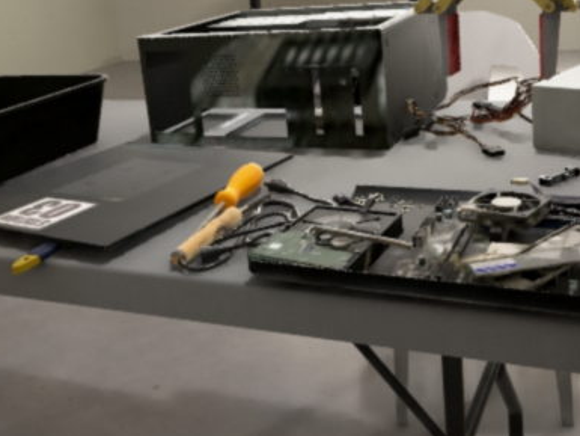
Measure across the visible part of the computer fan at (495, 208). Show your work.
Real size ≈ 8.0 cm
Edges: (464, 204), (548, 215)
Apparent size = √((548 - 464)² + (215 - 204)²) = 85 px
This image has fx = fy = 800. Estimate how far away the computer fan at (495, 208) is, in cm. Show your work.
Depth = focal length · real size / apparent size = 800 · 8.0 / 85 = 75.3 cm
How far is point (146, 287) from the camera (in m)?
0.784
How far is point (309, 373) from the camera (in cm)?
193.1
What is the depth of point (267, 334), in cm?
214.0
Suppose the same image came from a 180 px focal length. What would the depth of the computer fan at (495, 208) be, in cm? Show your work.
Depth = focal length · real size / apparent size = 180 · 8.0 / 85 = 16.9 cm
